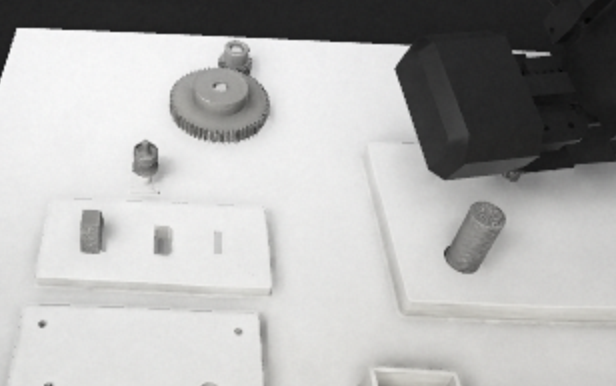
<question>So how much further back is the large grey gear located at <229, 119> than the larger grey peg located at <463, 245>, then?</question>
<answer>0.057 m</answer>
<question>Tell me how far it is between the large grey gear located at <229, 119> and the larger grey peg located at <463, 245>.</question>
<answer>0.149 m</answer>
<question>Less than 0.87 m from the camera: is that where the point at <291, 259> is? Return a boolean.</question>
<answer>true</answer>
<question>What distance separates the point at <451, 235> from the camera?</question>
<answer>0.374 m</answer>
